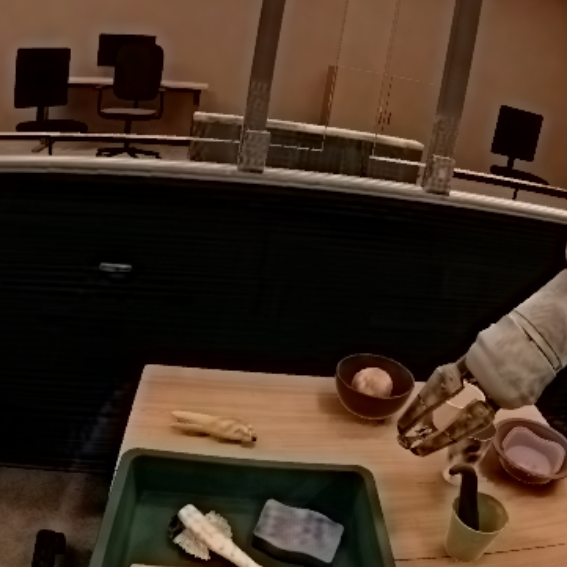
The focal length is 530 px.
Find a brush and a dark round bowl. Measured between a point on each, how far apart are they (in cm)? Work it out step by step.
Brush: pixel (204, 536), depth ~ 60.1 cm
Dark round bowl: pixel (399, 373), depth ~ 97.8 cm
Offset across the image ~ 33.0 cm
Depth offset = 97.8 - 60.1 = 37.7 cm
Straight-line distance = sqrt(offset across the image**2 + depth offset**2) = sqrt(33.0**2 + 37.7**2) = 50.1 cm
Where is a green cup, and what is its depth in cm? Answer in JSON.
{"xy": [475, 544], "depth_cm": 62.8}
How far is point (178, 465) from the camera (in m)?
0.670
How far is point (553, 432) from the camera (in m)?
0.885
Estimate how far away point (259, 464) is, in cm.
68.5
